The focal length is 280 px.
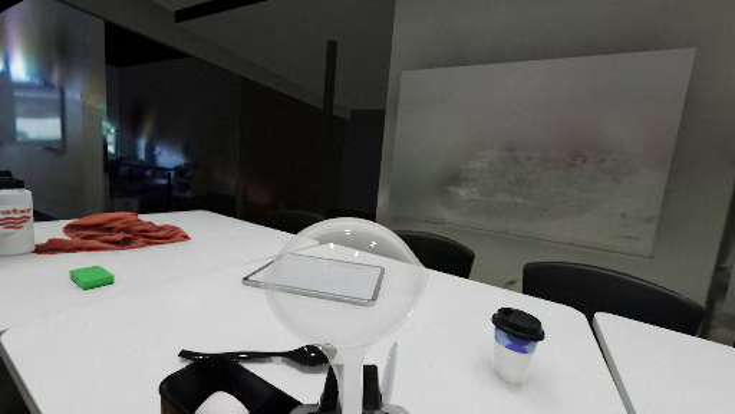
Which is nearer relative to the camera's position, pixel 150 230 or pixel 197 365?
pixel 197 365

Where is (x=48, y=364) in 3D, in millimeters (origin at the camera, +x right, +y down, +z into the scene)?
(-460, 227, 405)

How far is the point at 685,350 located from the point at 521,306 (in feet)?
1.073

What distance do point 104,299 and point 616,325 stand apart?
1.212 metres

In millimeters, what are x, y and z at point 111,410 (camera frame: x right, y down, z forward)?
(-314, 249, 345)

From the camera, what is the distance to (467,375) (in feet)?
1.560

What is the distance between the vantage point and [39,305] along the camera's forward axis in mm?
559

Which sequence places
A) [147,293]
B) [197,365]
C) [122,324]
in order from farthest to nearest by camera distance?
1. [147,293]
2. [122,324]
3. [197,365]

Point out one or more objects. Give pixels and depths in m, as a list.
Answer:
- paper coffee cup [506, 357]: 0.464 m
- translucent utensil [385, 387]: 0.196 m
- red cloth [83, 229]: 1.061 m
- translucent spoon [343, 315]: 0.086 m
- green block [89, 275]: 0.664 m

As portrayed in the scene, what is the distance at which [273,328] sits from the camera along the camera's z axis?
21.78 inches

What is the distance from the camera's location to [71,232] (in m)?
1.011

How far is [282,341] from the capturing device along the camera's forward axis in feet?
1.691

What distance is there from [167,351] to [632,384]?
79.8cm

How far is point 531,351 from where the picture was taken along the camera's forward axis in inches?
17.83

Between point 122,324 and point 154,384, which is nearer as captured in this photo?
point 154,384

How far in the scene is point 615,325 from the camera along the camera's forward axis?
28.27 inches

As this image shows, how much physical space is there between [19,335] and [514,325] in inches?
31.63

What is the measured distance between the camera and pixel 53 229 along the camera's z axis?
103.8cm
